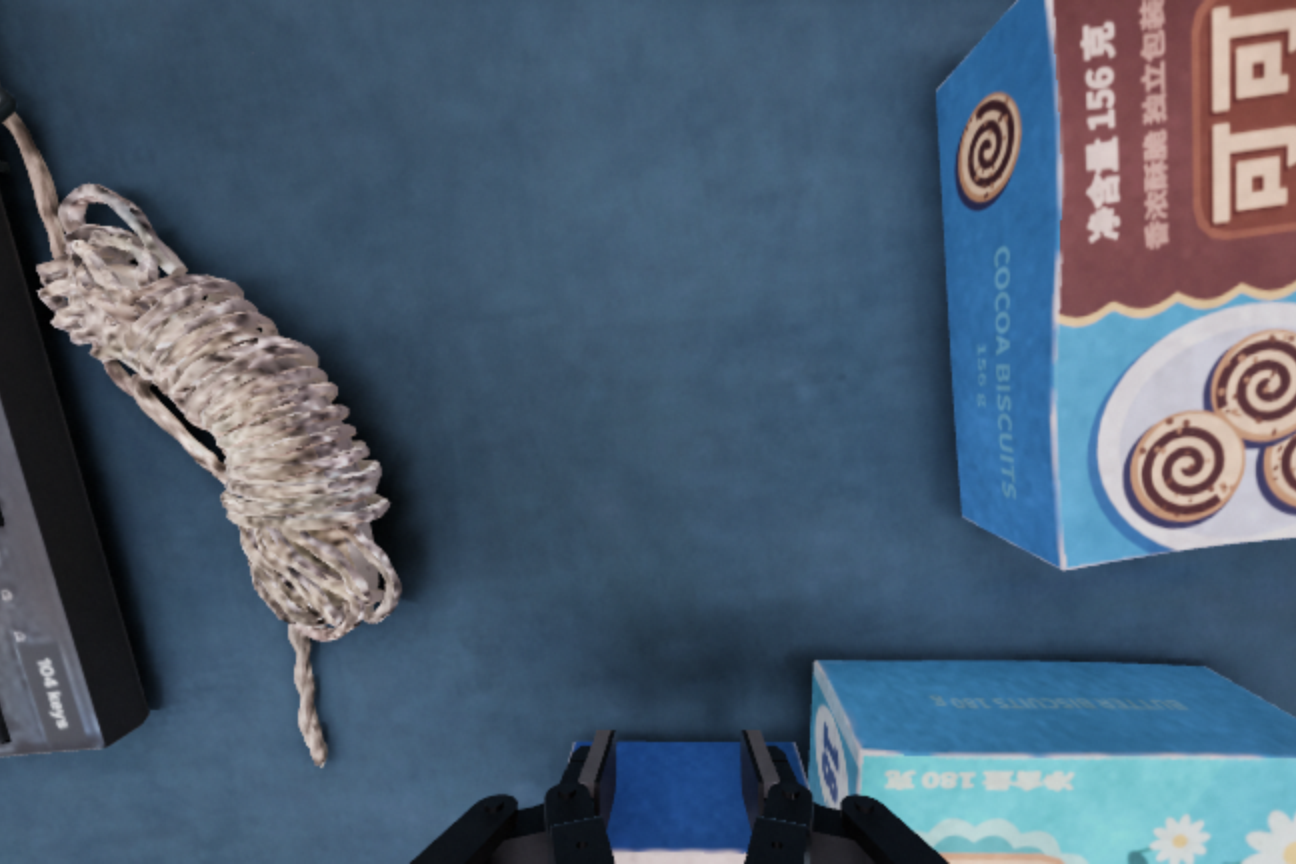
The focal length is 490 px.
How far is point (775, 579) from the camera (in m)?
0.201
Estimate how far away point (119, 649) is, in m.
0.194
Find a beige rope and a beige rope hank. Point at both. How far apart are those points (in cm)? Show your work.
Beige rope: pixel (181, 433), depth ≈ 18.7 cm
Beige rope hank: pixel (291, 555), depth ≈ 16.6 cm
Offset across the image ≈ 7.1 cm
Depth offset = 18.7 - 16.6 = 2.1 cm
Straight-line distance = √(offset across the image² + depth offset²) = √(7.1² + 2.1²) = 7.4 cm
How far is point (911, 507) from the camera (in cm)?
19.7
